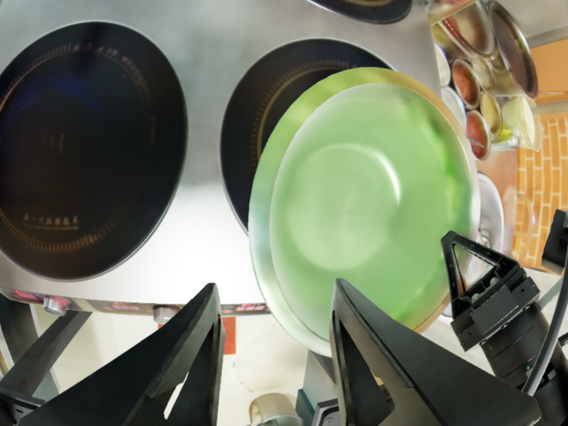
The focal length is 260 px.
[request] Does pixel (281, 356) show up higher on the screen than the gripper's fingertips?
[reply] no
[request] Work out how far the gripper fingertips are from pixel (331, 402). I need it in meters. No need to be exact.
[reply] around 0.33 meters
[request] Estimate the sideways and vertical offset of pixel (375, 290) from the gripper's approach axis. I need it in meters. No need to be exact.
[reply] right by 0.10 meters / down by 0.10 meters
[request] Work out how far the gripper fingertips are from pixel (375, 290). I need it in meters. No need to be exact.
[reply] around 0.17 meters
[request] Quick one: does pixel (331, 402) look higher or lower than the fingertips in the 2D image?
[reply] lower
